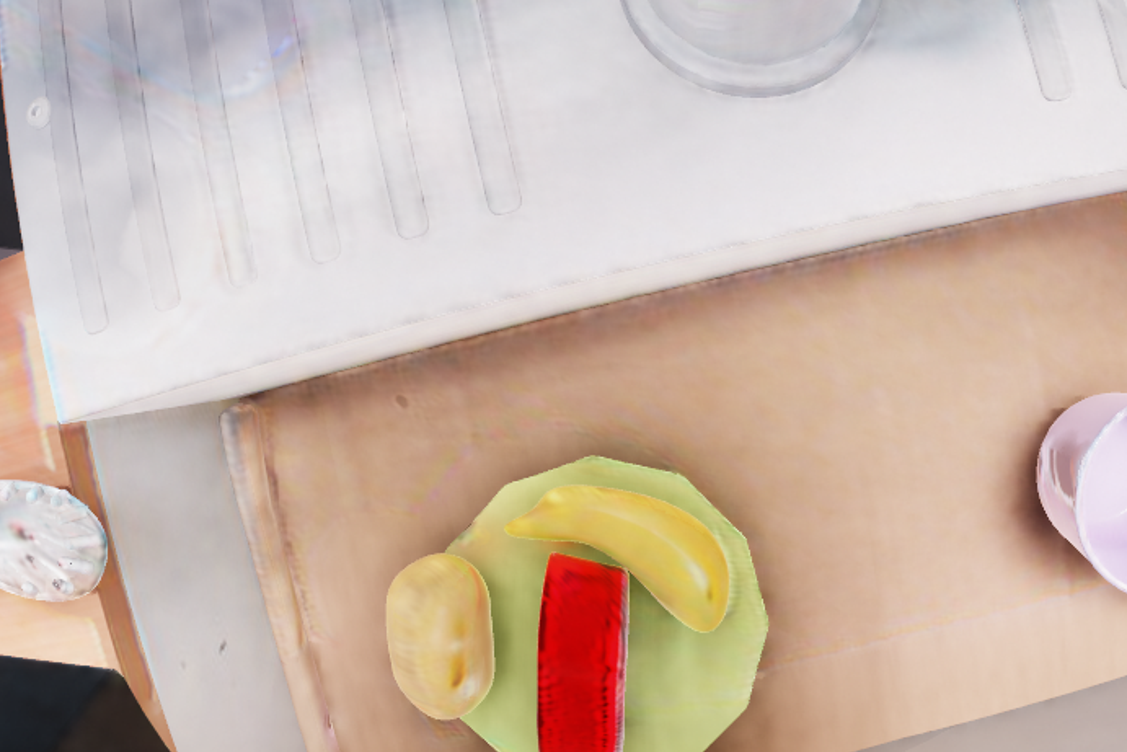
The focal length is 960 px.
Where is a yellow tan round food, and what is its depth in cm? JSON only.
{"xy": [442, 619], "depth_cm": 23.8}
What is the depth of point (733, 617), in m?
0.260
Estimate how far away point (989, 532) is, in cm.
26.8
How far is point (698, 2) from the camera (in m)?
0.142
